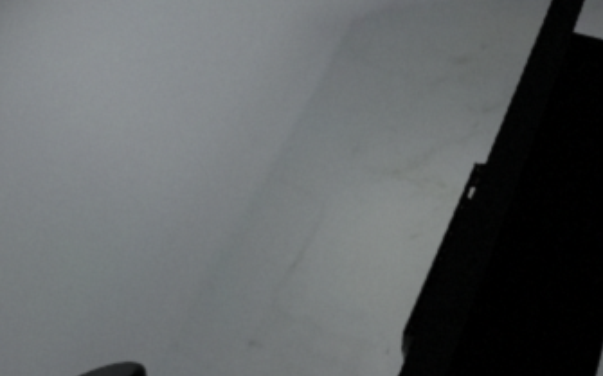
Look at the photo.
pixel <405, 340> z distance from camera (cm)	49.3
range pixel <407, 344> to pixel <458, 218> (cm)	16.7
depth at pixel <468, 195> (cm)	53.2
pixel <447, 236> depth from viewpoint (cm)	52.0
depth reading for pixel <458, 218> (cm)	52.8
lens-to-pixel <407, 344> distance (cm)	50.1
